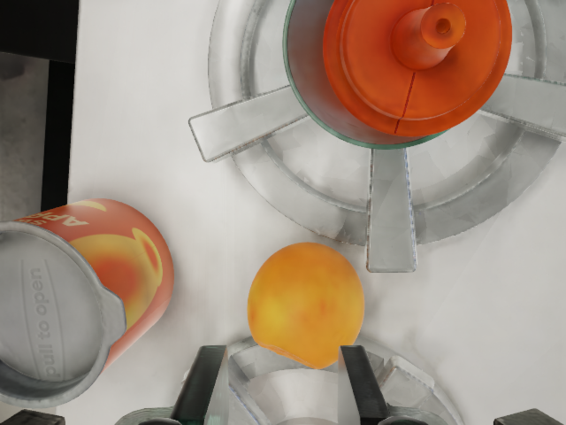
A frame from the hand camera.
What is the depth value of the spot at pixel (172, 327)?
Approximately 0.234 m.

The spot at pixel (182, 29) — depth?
About 0.211 m from the camera.

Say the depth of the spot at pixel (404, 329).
Estimated at 0.216 m.

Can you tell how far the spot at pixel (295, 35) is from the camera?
About 0.132 m.

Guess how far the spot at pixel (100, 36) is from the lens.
The depth is 0.217 m.

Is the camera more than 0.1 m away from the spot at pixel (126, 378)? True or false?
True.

